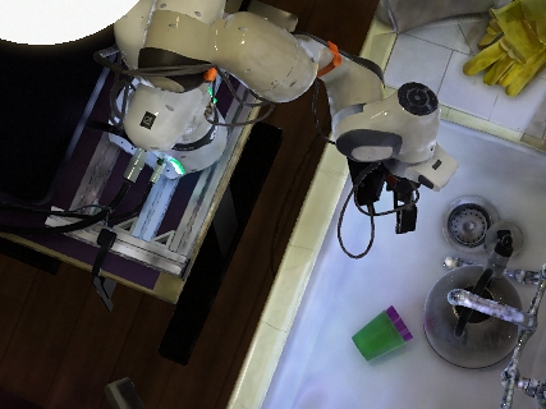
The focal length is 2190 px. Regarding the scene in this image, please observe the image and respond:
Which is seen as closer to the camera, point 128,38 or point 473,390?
point 128,38

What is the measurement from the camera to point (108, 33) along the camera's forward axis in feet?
13.19

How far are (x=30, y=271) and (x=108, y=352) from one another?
0.27 meters

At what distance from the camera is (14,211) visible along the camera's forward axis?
13.550 feet

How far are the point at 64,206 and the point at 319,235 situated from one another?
0.48 metres

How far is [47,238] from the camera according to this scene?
4.12 m

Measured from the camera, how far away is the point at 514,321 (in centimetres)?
386.7

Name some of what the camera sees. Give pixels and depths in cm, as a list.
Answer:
- yellow rubber gloves (527,27): 413.9 cm
- purple cup (403,332): 416.6 cm
- drain basket (477,224): 430.2 cm

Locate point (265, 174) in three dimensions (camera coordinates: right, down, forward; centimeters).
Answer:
(-1.7, -6.8, 498.1)

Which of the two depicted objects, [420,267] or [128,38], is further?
[420,267]

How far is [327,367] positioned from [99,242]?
52.1cm

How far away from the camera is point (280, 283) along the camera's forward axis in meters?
4.07

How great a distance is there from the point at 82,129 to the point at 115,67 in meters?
0.74

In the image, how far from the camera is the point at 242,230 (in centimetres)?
496.8

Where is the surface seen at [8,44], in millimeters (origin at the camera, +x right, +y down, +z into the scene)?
(-488, -296, 4028)

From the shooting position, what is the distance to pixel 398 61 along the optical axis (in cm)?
418.4

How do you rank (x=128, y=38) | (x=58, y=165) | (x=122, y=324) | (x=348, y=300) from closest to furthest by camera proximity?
(x=128, y=38) < (x=58, y=165) < (x=348, y=300) < (x=122, y=324)

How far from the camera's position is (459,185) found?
14.133 ft
